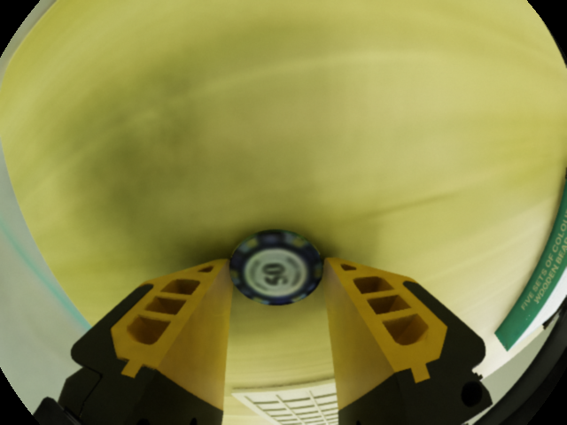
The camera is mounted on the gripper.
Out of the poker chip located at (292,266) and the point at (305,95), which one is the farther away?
The poker chip located at (292,266)

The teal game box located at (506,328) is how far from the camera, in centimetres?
Roughly 13.4 centimetres

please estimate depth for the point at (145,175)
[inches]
Roughly 3.0 inches

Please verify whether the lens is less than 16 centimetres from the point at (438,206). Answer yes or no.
Yes

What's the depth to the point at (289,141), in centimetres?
Roughly 7.3 centimetres

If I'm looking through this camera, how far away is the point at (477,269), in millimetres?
Roughly 104 millimetres

